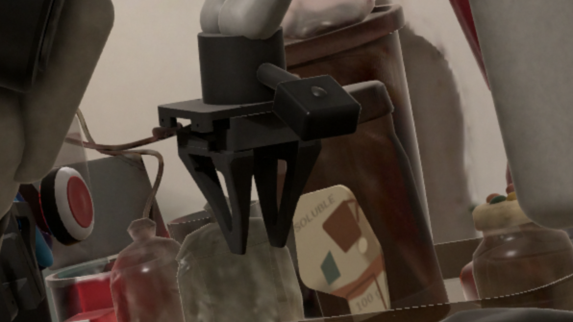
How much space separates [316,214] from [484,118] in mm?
311

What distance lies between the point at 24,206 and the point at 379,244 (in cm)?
48.2

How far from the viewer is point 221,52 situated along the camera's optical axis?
2.39 m

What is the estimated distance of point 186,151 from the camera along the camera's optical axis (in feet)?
7.95

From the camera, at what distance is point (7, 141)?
1796mm

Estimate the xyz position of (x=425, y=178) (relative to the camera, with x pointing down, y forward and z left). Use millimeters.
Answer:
(14, 2984, -113)

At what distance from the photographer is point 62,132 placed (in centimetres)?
181.2

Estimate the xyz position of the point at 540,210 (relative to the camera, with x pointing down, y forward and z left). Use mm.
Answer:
(27, 1966, -136)

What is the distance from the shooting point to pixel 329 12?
2.82 metres

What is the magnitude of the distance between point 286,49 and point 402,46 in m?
0.18

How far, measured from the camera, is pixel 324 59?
9.245 feet

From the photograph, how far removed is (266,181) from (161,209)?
28.44 inches

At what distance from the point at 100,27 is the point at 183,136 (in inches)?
25.34

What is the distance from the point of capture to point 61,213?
2.23 m

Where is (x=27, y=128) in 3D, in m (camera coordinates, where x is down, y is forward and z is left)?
(-0.016, 1.805, 0.127)

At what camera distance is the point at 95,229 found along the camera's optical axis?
291.7 centimetres

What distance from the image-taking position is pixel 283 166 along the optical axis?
2839 mm
